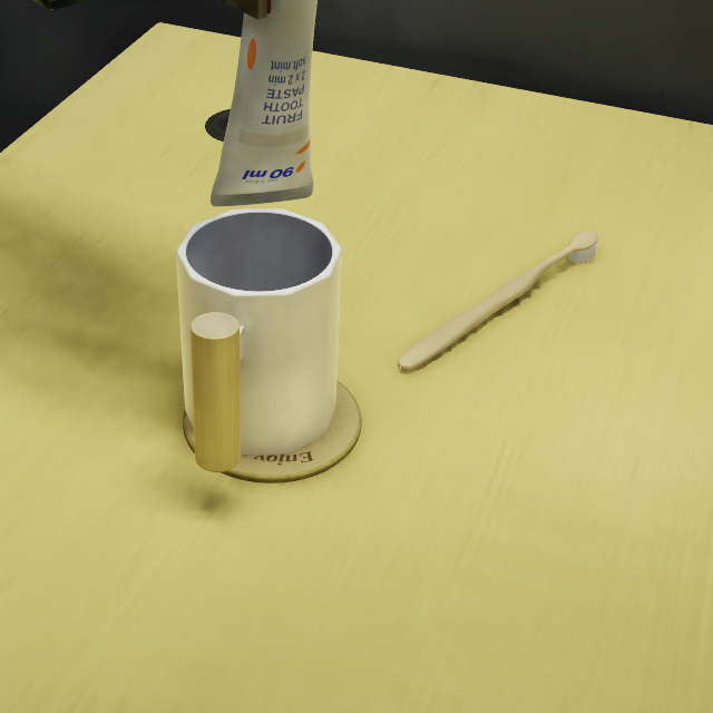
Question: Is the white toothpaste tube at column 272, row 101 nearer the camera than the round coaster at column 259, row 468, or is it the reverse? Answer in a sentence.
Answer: The white toothpaste tube is the nearer one.

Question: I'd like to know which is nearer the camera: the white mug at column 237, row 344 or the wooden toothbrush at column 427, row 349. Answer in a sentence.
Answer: I'd say the white mug.

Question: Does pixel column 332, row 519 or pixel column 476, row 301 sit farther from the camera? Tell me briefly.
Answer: Looks like pixel column 476, row 301.

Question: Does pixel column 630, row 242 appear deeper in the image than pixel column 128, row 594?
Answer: yes

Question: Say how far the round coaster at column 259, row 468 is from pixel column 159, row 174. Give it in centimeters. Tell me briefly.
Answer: Straight line: 32.8 centimeters.

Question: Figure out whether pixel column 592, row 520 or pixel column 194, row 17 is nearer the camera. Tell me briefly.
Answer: Closer: pixel column 592, row 520

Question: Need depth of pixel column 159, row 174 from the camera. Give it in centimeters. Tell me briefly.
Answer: Approximately 92.9 centimeters.

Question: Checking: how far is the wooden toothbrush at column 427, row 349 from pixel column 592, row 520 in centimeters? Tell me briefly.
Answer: Roughly 15.5 centimeters.

